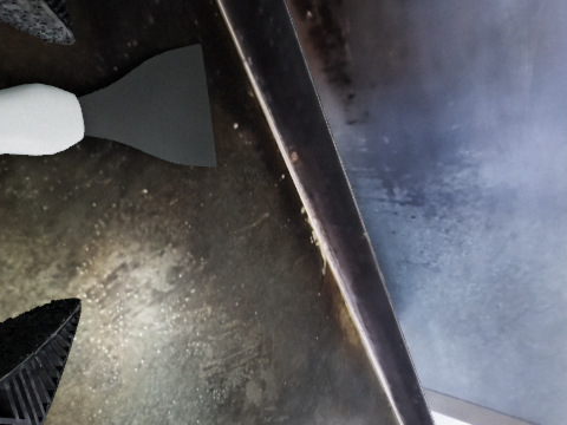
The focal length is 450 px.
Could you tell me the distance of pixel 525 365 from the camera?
770mm

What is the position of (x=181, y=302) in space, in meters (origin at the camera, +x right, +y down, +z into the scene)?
(-0.086, 0.076, 0.376)

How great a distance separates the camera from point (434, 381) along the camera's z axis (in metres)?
0.957

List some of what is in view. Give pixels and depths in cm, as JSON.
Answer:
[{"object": "scraper", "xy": [150, 117], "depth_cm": 33.4}]

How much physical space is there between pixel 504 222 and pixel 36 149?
0.548 metres

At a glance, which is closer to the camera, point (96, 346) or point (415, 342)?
point (96, 346)

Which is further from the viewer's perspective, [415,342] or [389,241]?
[415,342]

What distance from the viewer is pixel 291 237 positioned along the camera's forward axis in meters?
0.495

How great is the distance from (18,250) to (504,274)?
61.6cm

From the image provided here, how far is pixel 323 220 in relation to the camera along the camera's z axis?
0.520 metres

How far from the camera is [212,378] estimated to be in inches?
16.16

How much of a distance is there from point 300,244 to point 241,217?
0.347 ft

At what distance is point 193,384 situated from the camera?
0.392 m

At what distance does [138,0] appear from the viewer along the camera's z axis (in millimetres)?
327

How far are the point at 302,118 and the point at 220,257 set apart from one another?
0.508ft

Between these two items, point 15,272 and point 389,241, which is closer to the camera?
point 15,272

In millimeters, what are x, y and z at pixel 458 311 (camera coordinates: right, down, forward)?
(293, 165, 758)

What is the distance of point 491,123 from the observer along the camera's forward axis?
20.03 inches
